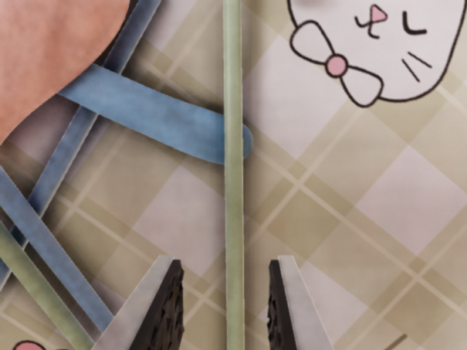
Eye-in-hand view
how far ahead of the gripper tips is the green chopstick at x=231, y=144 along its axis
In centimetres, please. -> Estimated 3.4 centimetres.
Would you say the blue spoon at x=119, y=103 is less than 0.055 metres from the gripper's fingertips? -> No
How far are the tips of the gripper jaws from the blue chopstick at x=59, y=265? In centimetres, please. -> Close to 7.5 centimetres.
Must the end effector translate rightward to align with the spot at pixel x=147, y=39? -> No
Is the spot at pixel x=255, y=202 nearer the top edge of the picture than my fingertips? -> Yes.
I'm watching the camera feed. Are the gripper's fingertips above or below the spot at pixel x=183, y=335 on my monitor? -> The gripper's fingertips appear above the spot at pixel x=183, y=335 in the picture.
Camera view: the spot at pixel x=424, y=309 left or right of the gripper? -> Hmm, right.
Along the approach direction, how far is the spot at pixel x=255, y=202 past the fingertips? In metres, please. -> Estimated 0.051 metres.
